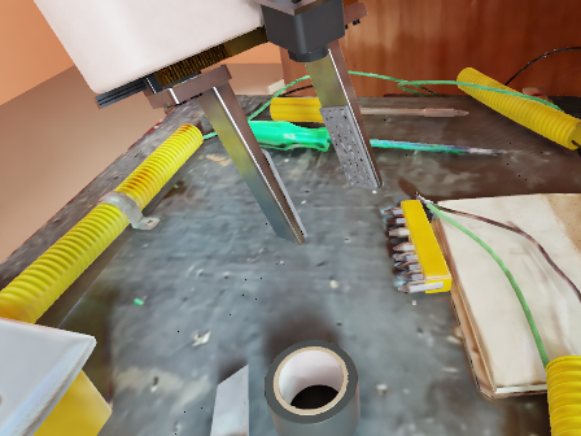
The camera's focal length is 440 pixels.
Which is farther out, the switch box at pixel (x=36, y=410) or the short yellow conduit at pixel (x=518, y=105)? the short yellow conduit
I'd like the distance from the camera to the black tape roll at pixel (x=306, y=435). around 176 mm
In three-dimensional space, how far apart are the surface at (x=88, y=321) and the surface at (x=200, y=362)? around 81 mm
